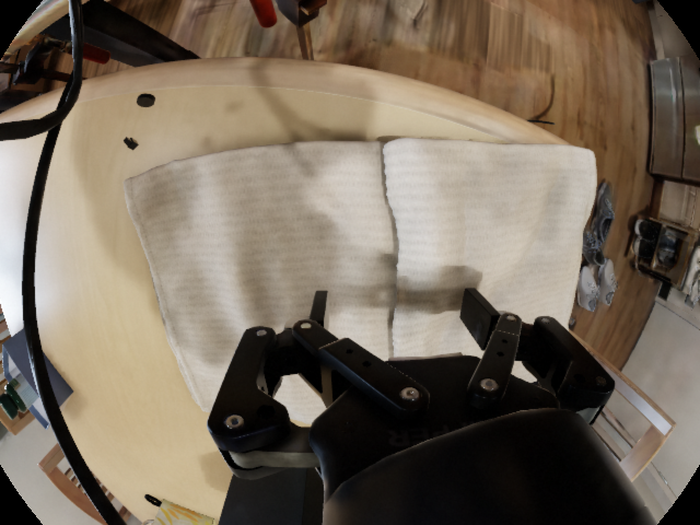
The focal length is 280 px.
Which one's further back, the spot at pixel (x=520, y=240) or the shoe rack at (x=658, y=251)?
I'd go with the shoe rack at (x=658, y=251).
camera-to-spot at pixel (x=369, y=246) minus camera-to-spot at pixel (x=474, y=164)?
Roughly 2.6 centimetres farther from the camera.
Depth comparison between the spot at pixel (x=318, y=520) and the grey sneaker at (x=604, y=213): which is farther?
Probably the grey sneaker at (x=604, y=213).
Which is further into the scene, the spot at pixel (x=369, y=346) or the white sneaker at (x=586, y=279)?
My answer is the white sneaker at (x=586, y=279).
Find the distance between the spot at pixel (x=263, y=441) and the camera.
It's 6.5 centimetres away.
